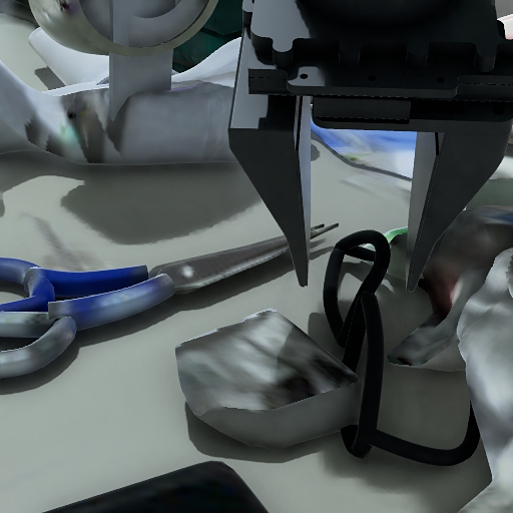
The real width of the crumpled grey chunk near column 298, row 392 is roughly 0.05 m.
Along the camera's viewing axis, the crumpled grey chunk near column 298, row 392 is 0.30 m out.
The depth of the black spectacles is 0.34 m.
